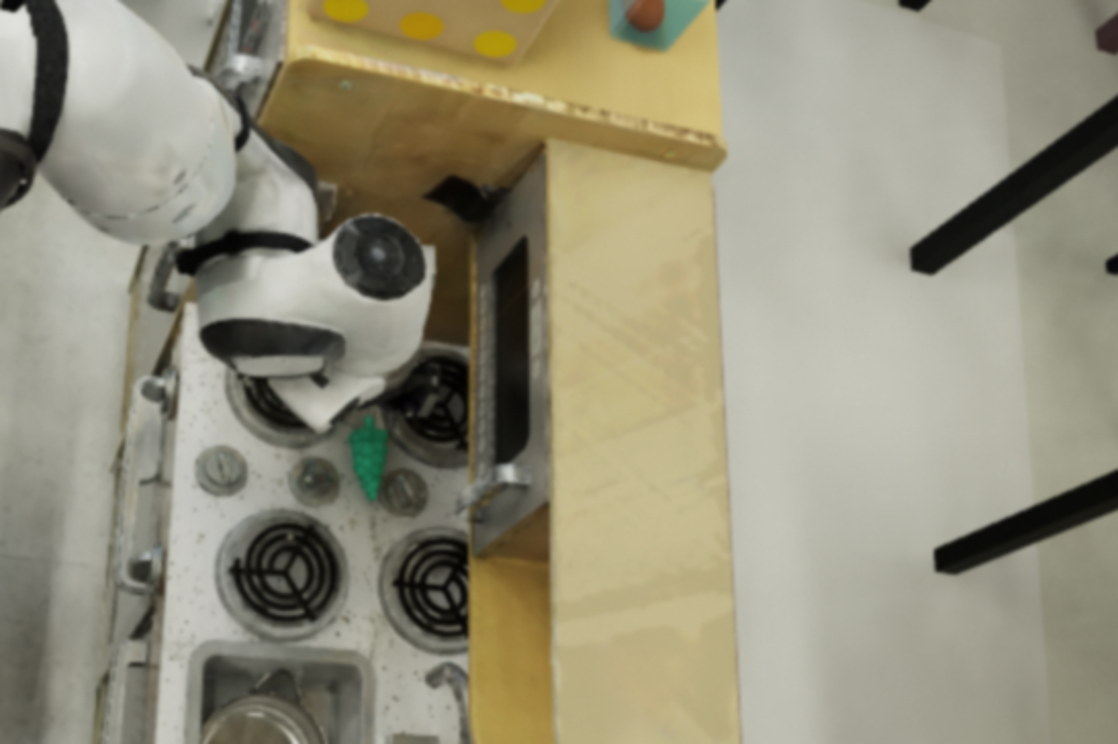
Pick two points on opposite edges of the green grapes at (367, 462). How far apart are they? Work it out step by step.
True size ≈ 8.6 cm
Edges: (367, 416), (367, 500)
Apparent size = 500 − 416 = 84 px
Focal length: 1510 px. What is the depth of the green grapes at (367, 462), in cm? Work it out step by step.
Depth = focal length × true size / apparent size = 1510 × 8.6 / 84 = 154.6 cm
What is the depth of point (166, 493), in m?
1.557
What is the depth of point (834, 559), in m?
2.453
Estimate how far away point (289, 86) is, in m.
1.194
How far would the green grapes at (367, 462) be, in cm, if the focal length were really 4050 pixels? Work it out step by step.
Depth = focal length × true size / apparent size = 4050 × 8.6 / 84 = 414.6 cm
